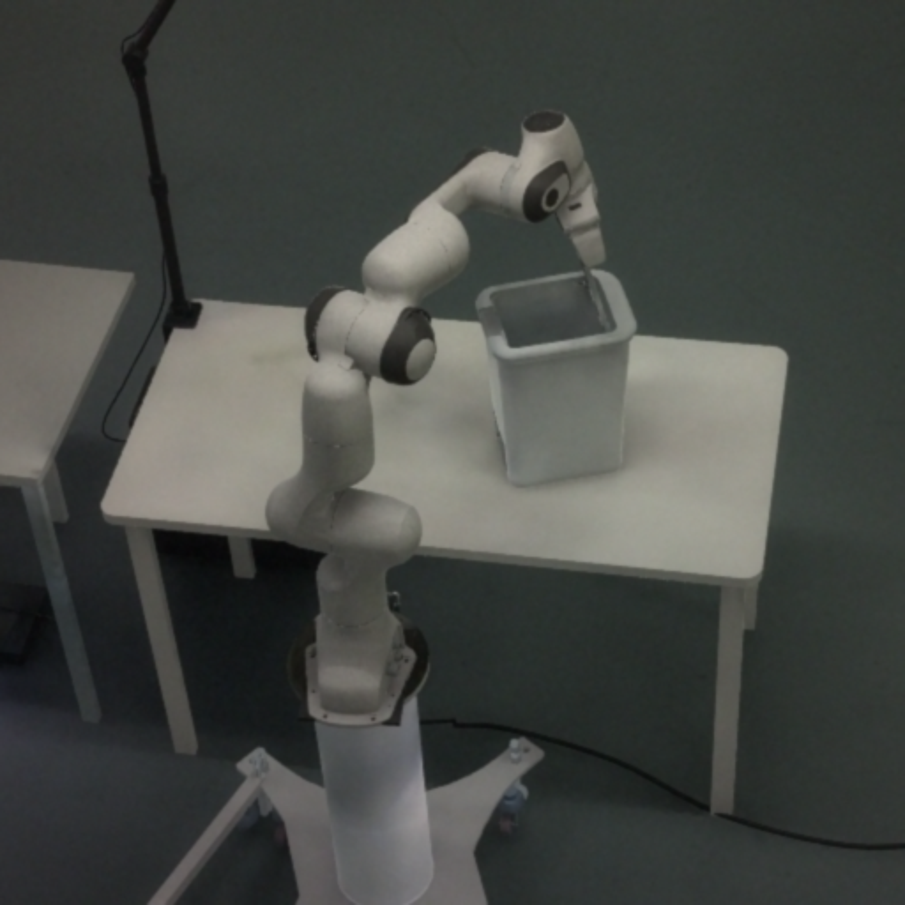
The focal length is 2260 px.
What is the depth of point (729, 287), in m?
5.592
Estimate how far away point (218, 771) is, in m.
4.611
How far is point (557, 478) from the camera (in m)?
4.089
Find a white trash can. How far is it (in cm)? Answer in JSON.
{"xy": [543, 352], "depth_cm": 385.2}
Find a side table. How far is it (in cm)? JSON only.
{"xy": [39, 410], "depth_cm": 430.2}
